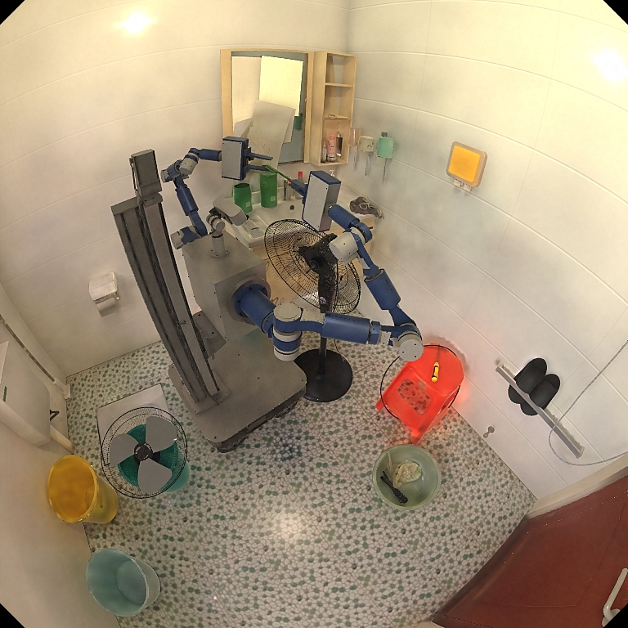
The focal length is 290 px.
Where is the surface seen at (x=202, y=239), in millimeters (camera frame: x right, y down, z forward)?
(-399, -265, 978)

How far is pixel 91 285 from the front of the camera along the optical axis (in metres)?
1.320

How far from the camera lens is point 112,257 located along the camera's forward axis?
54.19 inches

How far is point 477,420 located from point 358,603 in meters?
1.205

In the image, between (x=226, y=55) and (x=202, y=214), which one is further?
(x=202, y=214)

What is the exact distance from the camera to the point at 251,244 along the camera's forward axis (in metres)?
1.308

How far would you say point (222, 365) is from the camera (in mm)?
1378

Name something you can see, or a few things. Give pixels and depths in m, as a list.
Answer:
- yellow bucket (95,501): 0.856 m
- red plastic stool (443,395): 1.236 m
- light blue bucket (131,585): 0.783 m
- pale green basin (432,475): 1.286 m

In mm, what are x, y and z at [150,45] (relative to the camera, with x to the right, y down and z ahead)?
(-742, -1222, 786)

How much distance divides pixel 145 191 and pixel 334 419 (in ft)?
4.735

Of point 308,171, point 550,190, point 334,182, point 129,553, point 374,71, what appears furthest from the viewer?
point 308,171

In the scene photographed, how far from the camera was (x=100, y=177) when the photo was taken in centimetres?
107.8

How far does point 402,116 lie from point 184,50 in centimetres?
112.7

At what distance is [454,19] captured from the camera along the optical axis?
68.7cm

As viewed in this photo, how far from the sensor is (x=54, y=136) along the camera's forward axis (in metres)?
0.801

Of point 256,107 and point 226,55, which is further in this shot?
point 256,107

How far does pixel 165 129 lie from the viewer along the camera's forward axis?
1.122 metres

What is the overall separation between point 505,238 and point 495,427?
1.049 meters
